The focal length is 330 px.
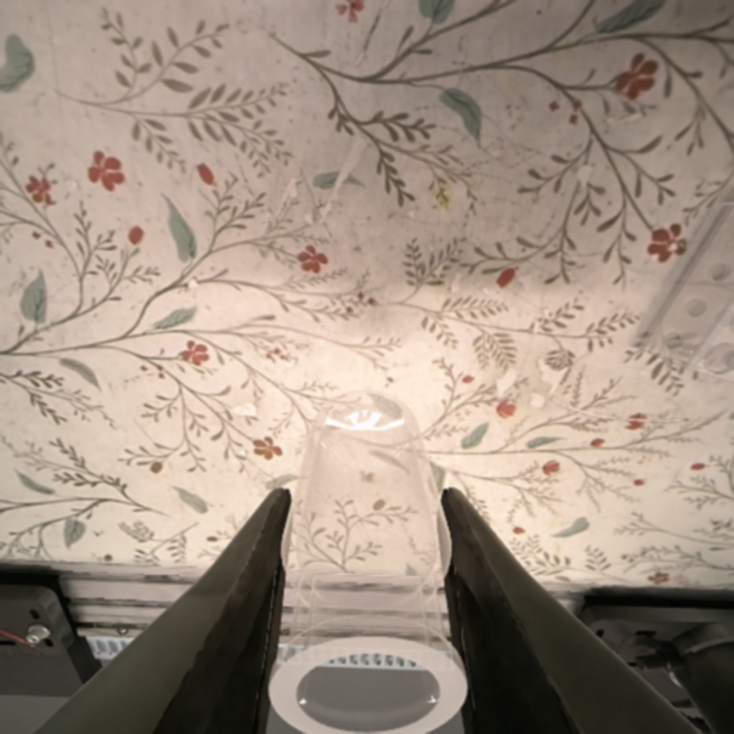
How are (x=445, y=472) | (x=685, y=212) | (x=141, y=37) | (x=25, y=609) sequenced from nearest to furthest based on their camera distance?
(x=141, y=37) → (x=685, y=212) → (x=445, y=472) → (x=25, y=609)

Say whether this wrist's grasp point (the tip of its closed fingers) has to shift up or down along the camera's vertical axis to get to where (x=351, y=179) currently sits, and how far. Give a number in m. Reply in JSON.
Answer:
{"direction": "up", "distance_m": 0.132}

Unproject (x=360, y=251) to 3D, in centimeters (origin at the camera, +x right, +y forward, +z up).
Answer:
(-0.3, 17.3, 6.0)

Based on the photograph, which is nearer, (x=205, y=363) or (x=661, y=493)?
(x=205, y=363)

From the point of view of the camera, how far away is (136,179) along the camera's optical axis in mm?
162

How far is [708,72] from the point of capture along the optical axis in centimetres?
14.4

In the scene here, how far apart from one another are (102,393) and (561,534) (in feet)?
1.069

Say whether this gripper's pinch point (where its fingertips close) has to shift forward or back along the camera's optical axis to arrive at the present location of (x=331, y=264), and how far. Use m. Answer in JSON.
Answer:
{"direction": "forward", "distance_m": 0.075}

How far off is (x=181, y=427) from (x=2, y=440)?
12.2 cm

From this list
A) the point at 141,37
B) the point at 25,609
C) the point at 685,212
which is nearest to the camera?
the point at 141,37

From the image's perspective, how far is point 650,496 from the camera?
23.0cm

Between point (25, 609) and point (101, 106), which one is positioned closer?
point (101, 106)

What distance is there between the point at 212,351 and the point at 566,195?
0.671 feet

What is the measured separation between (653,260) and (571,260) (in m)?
0.042

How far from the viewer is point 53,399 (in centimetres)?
20.8

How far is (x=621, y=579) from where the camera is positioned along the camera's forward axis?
261 millimetres

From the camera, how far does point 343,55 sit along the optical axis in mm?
144

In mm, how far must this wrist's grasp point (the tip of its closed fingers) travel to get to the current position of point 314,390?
111

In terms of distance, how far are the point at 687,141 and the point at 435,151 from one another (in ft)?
0.379

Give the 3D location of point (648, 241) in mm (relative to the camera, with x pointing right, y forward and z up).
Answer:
(143, 169, 64)

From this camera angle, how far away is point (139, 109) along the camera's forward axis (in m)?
0.152

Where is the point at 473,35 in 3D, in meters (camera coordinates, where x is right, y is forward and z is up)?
(0.045, 0.141, 0.140)

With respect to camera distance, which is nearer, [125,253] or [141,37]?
[141,37]

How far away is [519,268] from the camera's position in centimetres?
17.5

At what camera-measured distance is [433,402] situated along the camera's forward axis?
0.674 ft

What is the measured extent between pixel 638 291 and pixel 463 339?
0.094 metres

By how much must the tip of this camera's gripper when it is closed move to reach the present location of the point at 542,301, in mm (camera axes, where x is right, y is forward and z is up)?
(96, 81, 77)
